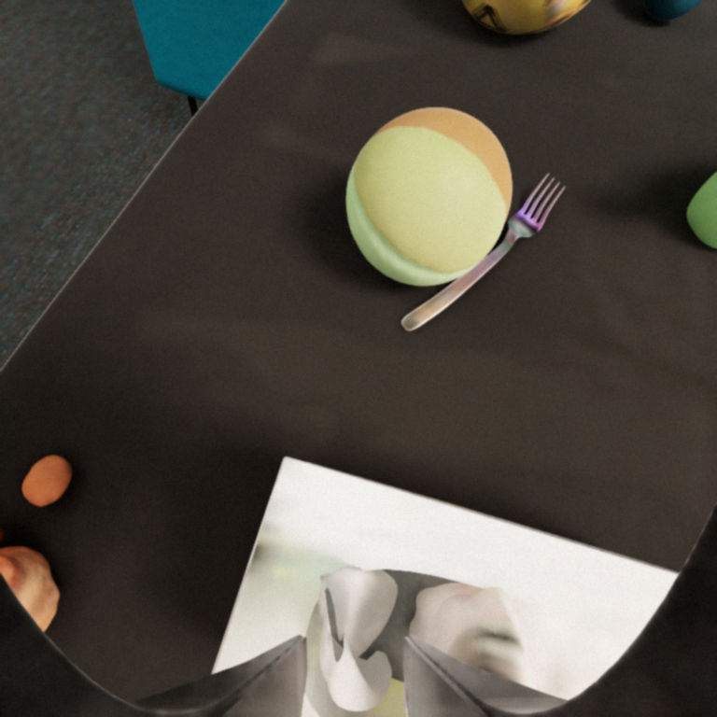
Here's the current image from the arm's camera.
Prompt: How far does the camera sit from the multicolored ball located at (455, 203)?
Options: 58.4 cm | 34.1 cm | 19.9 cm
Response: 19.9 cm

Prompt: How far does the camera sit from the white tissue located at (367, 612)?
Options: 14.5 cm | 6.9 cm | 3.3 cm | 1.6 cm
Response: 14.5 cm

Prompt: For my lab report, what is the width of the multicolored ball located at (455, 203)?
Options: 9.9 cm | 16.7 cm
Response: 9.9 cm

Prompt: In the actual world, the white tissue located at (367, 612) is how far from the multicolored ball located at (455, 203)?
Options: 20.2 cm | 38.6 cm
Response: 20.2 cm

